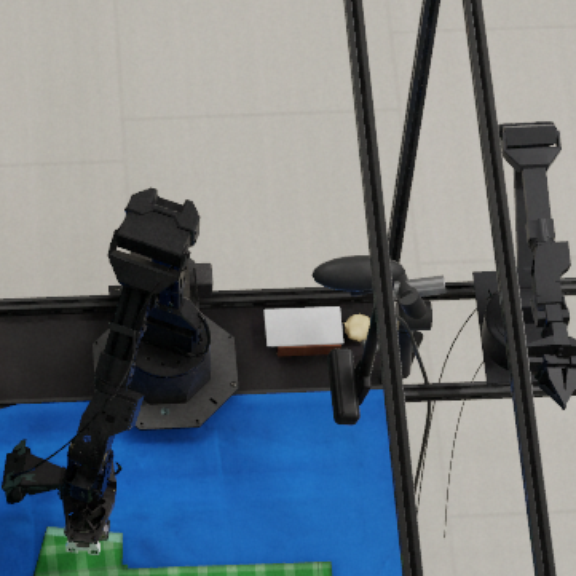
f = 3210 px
**I wonder if pixel [485, 541] is further away from the camera than pixel [238, 369].**
yes

**How far back from the lens is pixel [43, 47]? Round it.**
Somewhere near 5.8 metres.

**Can you tell how far pixel [48, 324] is from the camera? Round it.**
4.7 metres from the camera.

**Distance of pixel [398, 423] from the lens? Round it.**
About 3.4 metres.

**How far apart are pixel [152, 190] and pixel [398, 423] in real space, point to point? Round it.**
Somewhere around 0.9 metres.

